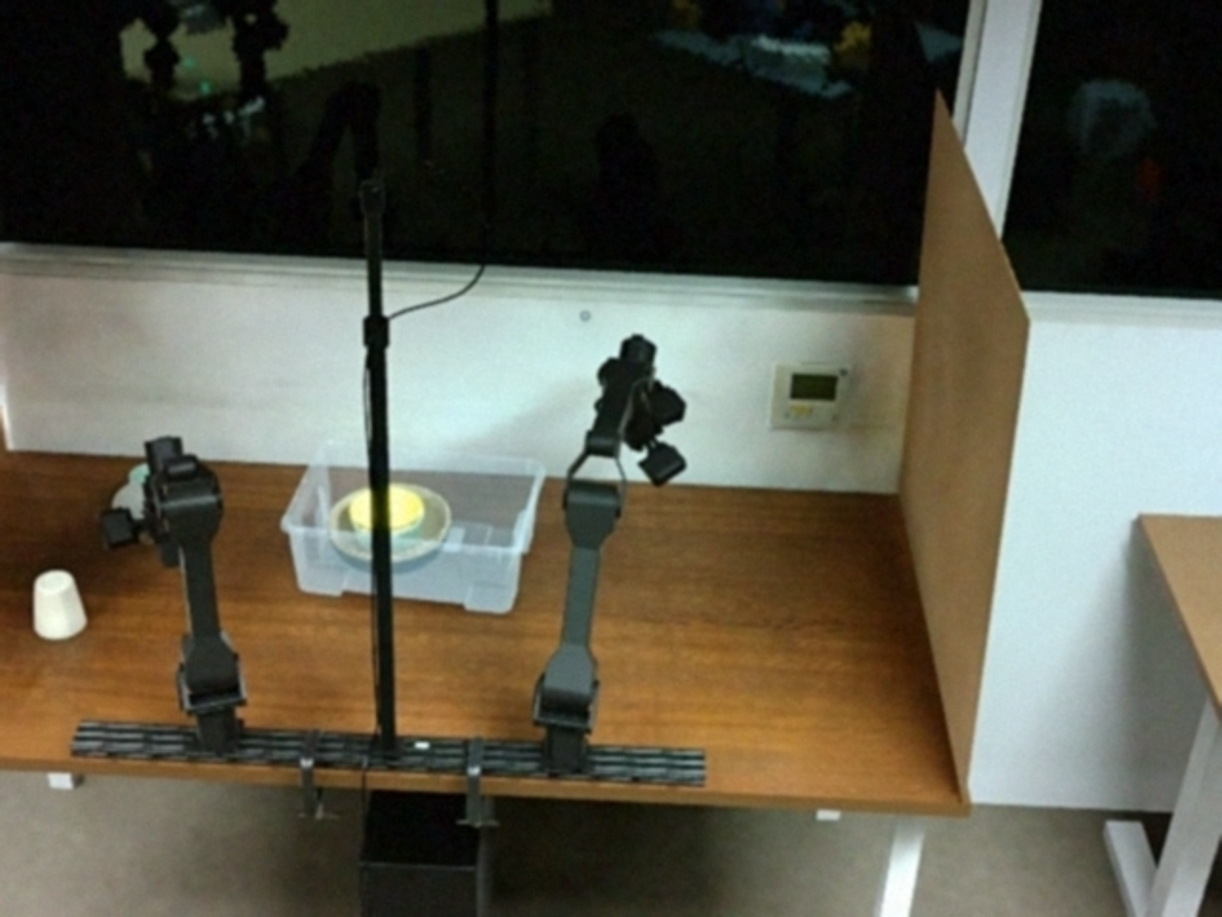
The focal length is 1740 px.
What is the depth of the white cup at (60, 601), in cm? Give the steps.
True size ≈ 10.2 cm
Edge pixels: (60, 571), (60, 637)
Size in the image = 637 - 571 = 66 px
Distance from the camera = focal length · true size / size in the image = 1740 · 10.2 / 66 = 268.9 cm
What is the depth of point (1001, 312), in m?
2.231
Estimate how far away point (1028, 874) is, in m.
3.377
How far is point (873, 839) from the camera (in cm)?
344.0
